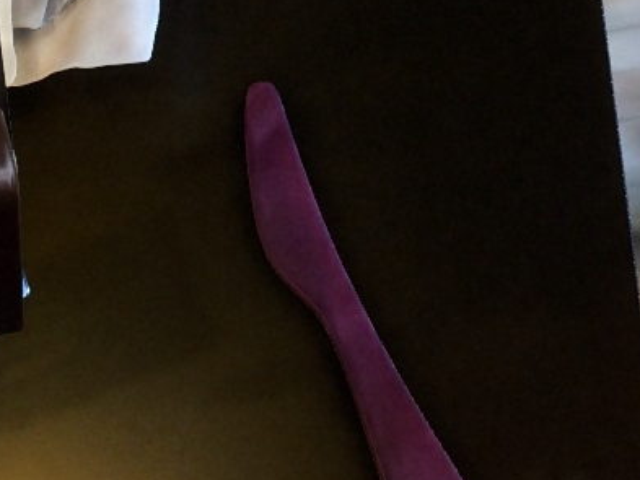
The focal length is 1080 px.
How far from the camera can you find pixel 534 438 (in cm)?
28.6

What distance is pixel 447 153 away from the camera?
0.327 m

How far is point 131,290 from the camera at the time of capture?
1.126 ft

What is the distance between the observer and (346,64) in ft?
1.152

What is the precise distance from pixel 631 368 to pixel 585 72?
0.302 ft

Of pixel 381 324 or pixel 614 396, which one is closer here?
pixel 614 396

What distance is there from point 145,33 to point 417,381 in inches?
5.80

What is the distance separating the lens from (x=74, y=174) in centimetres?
36.8

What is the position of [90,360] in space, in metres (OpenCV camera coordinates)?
(-0.071, 0.037, 0.338)

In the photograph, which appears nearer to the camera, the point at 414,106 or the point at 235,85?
the point at 414,106

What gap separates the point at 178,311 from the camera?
33.5 centimetres

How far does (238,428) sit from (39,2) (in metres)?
0.173

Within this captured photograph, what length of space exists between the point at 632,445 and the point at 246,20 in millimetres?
190

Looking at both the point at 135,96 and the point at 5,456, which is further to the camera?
the point at 135,96

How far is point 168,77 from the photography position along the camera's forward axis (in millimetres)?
372

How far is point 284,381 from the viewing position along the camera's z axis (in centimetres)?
31.5

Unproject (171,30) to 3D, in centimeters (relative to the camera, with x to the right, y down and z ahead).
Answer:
(-5.2, -7.4, 38.0)

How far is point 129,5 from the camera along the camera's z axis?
364 millimetres

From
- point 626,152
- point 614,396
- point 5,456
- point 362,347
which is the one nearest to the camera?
point 614,396

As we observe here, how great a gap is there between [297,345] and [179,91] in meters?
0.104

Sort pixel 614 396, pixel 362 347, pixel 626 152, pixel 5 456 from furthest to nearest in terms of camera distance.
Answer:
pixel 626 152
pixel 5 456
pixel 362 347
pixel 614 396

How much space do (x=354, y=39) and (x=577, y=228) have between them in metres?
0.100

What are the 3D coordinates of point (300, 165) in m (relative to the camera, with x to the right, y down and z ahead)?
(-0.006, -0.023, 0.336)
